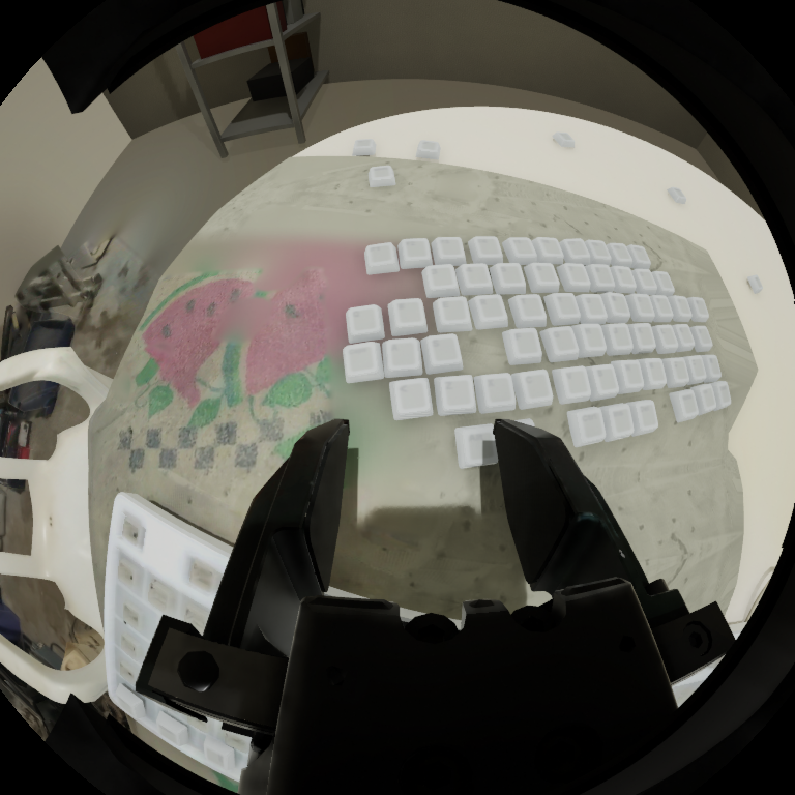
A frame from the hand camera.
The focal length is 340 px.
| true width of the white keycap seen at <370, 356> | 0.6 inches |
